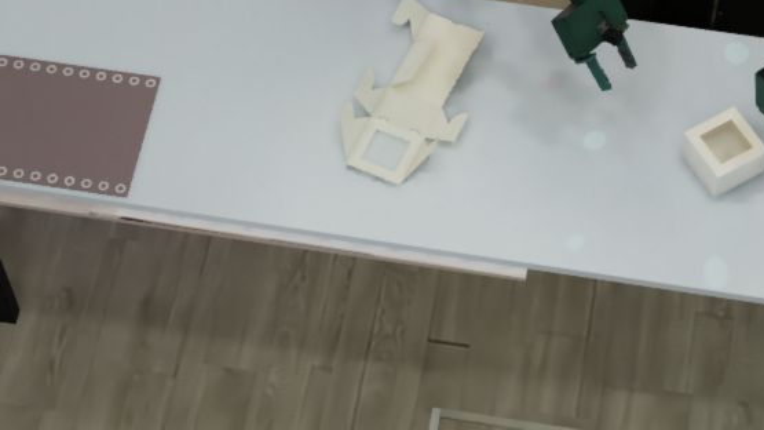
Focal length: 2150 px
Am I right that the cream window box at (x=731, y=150) is wider than 0.3m?
=> no
What's the distance from my viewpoint to the unfolded cream box at (x=426, y=98)? A rough figure will do.
=> About 4.4m from the camera.
